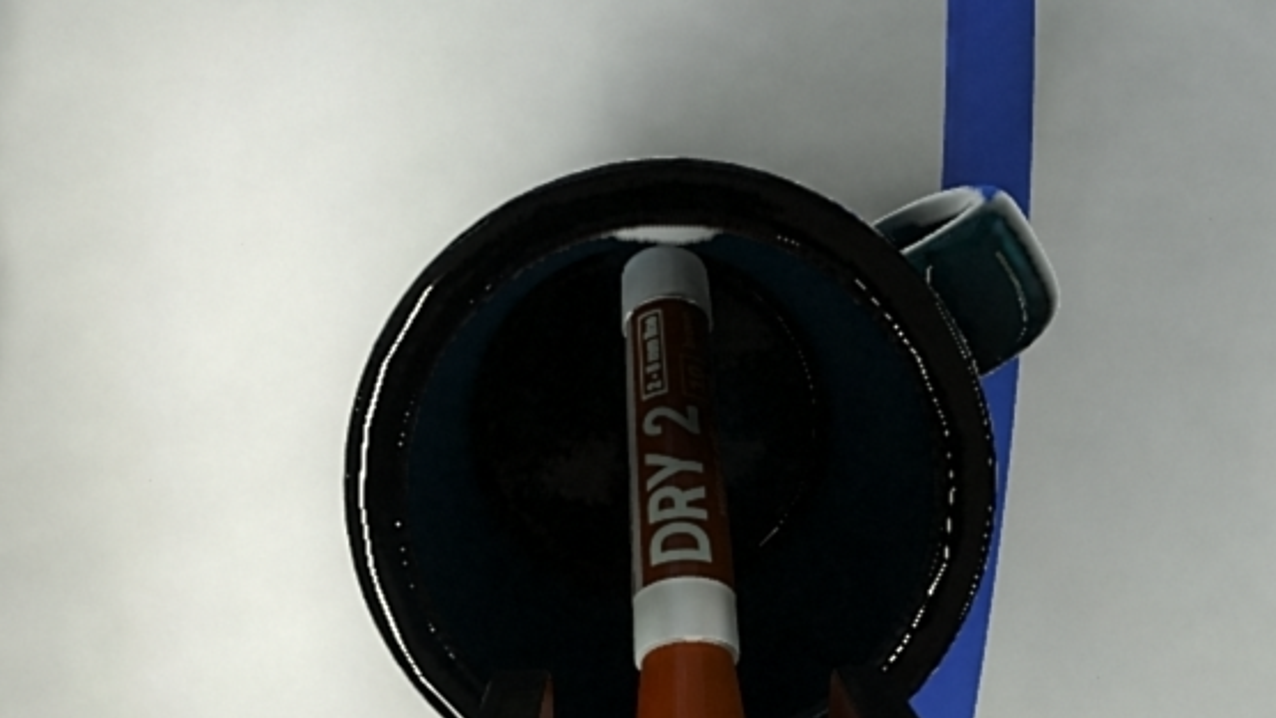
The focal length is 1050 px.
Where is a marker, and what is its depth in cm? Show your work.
Pixel: (678, 292)
Opposite edges: (628, 458), (722, 454)
Span in pixels = sqrt((722 - 628)**2 + (458 - 454)**2) = 94 px
Actual span ~ 1.7 cm
Depth = focal length * actual span / span in pixels = 1050 * 1.7 / 94 = 19.0 cm
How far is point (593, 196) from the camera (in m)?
0.150
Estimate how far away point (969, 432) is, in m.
0.157
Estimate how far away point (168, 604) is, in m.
0.255
